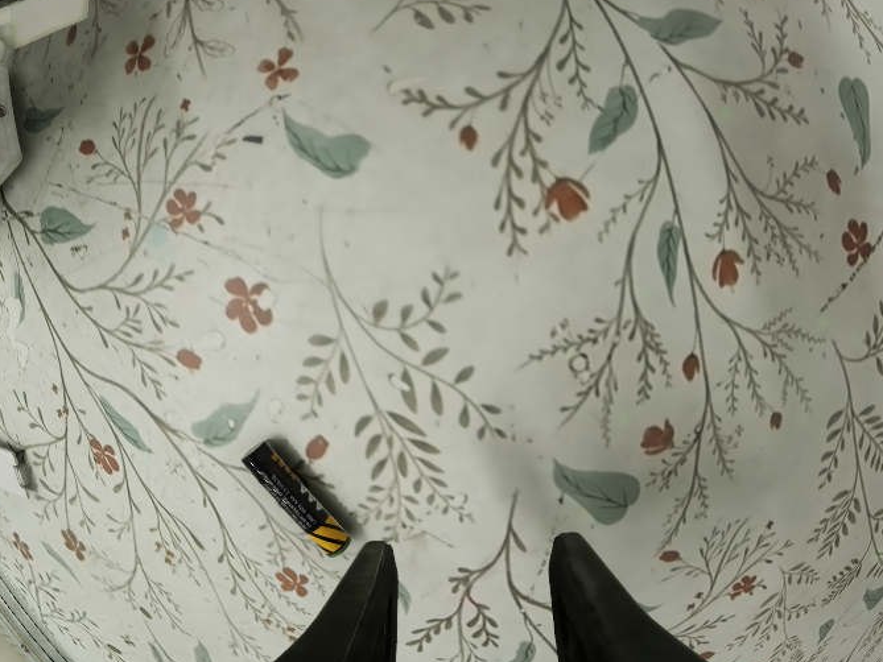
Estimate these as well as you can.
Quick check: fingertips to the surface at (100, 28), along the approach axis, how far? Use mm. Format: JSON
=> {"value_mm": 75}
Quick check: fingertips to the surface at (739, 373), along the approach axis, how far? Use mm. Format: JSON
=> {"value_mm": 44}
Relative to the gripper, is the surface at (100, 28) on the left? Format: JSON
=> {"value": true}
